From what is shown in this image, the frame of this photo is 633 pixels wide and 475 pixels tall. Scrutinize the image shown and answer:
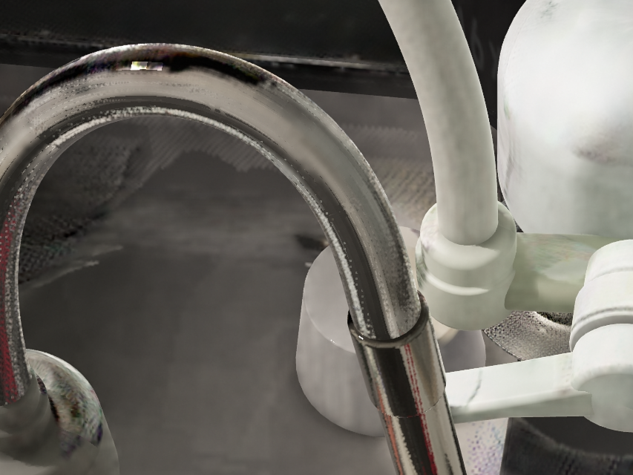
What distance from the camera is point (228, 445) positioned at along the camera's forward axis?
1.094 metres

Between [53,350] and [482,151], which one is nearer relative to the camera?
[482,151]

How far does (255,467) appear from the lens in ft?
3.562

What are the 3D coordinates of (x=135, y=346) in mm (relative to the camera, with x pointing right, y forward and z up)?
(-79, 1128, -47)

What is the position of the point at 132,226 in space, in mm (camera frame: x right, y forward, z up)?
(-83, 1163, 5)

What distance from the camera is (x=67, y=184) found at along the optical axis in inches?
45.81

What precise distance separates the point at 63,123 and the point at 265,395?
54.6cm

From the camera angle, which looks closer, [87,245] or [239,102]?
[239,102]

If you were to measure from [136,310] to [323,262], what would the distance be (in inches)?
3.99

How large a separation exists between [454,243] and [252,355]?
320mm

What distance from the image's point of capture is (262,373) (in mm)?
1115

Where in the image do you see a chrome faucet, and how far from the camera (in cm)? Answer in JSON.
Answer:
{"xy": [411, 356], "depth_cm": 58.6}

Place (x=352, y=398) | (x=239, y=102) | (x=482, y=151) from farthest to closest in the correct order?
(x=352, y=398) → (x=482, y=151) → (x=239, y=102)

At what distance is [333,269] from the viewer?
1.083 metres

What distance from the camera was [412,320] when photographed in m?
0.582

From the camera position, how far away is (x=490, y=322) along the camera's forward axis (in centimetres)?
83.4

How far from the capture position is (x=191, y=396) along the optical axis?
1.110 meters

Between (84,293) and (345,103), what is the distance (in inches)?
5.97
